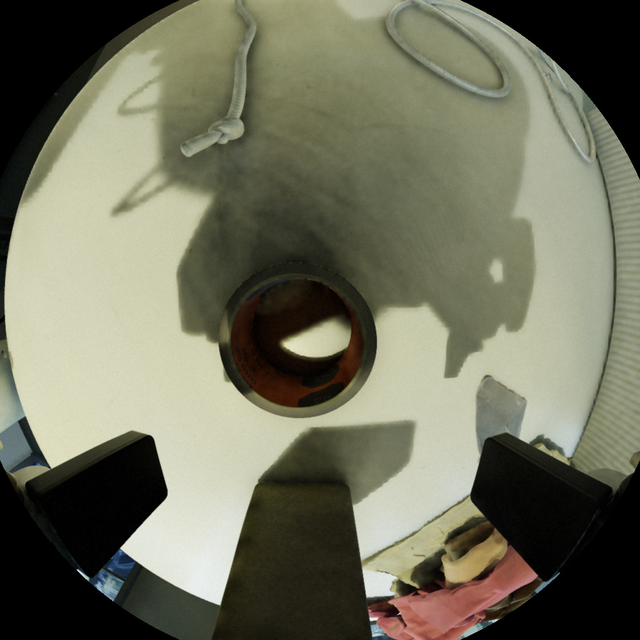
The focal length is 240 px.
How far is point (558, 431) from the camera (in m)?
0.106
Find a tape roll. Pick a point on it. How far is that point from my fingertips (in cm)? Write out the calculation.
Where the fingertips would meet: at (317, 463), depth ~ 5.9 cm
Tape roll: at (350, 367), depth ~ 7.5 cm
Forward = object depth - fingertip depth = 7.5 - 5.9 = 1.6 cm
Right of the fingertips ~ 1.0 cm
Down from the fingertips ~ -2.5 cm
Total distance = sqrt(forward**2 + right**2 + down**2) = sqrt(1.6**2 + 1.0**2 + (-2.5)**2) = 3.1 cm
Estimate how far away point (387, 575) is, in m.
0.128
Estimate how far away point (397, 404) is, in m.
0.097
